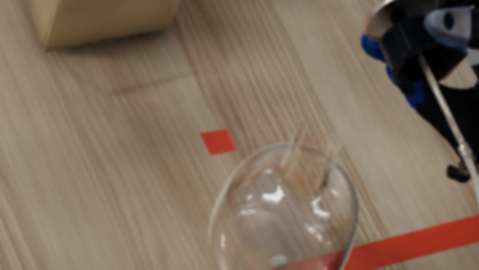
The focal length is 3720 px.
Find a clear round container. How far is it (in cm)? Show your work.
Pixel: (257, 218)
Endpoints: (219, 194), (356, 194)
Apparent span = 356 − 219 = 137 px
Real span ≈ 9.1 cm
Depth = focal length × real span ÷ apparent span = 3720 × 9.1 ÷ 137 = 247.1 cm
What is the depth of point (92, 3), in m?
2.560
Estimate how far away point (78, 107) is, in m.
2.566
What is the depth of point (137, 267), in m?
2.492
